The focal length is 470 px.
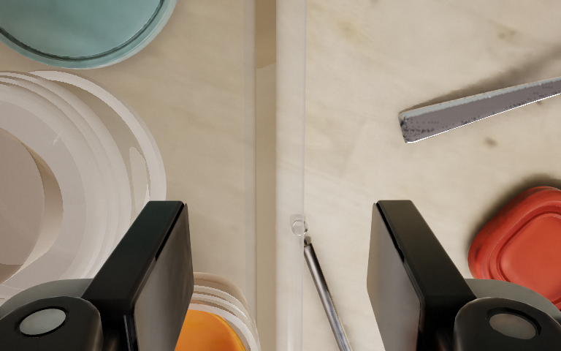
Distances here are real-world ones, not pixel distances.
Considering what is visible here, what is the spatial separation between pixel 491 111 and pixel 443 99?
0.078 feet

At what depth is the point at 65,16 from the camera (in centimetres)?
22.7

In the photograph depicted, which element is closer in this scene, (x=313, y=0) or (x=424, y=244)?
(x=424, y=244)

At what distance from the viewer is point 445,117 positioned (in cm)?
23.8

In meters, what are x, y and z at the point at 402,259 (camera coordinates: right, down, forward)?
(0.026, 0.018, 0.100)

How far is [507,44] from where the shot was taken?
0.236 m

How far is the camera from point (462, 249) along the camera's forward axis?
0.832 feet

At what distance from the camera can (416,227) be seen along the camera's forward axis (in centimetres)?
8.1

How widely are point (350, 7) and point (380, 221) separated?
0.175 meters

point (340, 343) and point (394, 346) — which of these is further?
point (340, 343)

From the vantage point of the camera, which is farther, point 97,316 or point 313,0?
point 313,0

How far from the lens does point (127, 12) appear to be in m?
0.226

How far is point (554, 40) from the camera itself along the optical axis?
23.6 cm

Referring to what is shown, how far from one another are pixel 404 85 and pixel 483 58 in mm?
42

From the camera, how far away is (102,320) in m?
0.060

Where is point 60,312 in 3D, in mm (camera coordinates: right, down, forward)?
(-25, 16, 53)

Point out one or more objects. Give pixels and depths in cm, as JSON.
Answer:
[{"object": "spoon", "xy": [416, 122], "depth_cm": 24.0}, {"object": "small metal whisk", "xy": [309, 256], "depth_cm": 24.8}]

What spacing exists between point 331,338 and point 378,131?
0.118 metres
